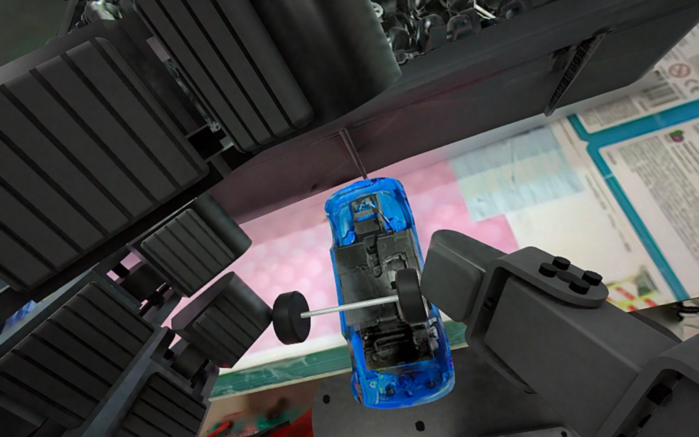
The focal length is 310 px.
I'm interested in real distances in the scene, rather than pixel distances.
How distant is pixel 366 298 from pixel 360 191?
0.07m

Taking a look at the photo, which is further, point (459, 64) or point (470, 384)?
point (470, 384)

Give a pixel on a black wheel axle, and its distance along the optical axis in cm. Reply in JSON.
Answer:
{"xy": [292, 323], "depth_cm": 11.6}

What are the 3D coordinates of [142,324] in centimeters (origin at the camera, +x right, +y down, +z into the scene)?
(-5.7, 2.9, 8.5)

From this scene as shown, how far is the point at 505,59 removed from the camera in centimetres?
14.4

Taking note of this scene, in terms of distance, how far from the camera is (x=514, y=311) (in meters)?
0.08

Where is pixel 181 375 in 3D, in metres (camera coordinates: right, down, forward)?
(-0.054, 0.050, 0.100)

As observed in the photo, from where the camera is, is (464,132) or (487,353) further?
(464,132)

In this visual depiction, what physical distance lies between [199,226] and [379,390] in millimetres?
144

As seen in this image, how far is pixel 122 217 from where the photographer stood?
0.04m

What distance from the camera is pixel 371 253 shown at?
196 millimetres

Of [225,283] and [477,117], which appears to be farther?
[477,117]

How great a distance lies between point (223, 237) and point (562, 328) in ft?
0.31

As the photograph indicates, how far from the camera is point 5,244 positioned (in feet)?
0.13

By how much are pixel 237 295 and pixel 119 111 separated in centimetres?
8.1

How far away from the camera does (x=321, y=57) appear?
0.102ft

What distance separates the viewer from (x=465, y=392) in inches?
17.35

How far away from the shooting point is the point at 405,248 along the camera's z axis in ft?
0.61
